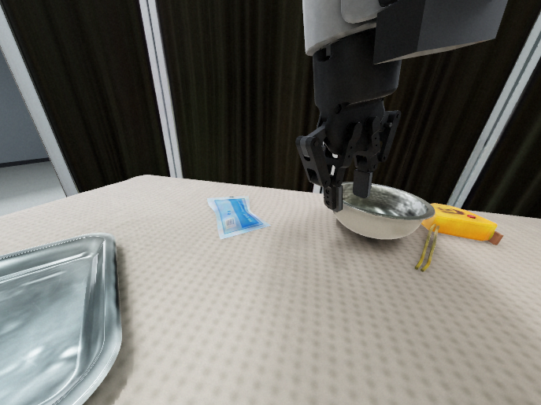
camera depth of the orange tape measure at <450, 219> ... 28 cm
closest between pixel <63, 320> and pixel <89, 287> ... pixel <63, 320>
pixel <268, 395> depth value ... 11 cm
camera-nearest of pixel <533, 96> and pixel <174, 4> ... pixel <174, 4>
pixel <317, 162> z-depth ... 18 cm
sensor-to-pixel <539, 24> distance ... 55 cm
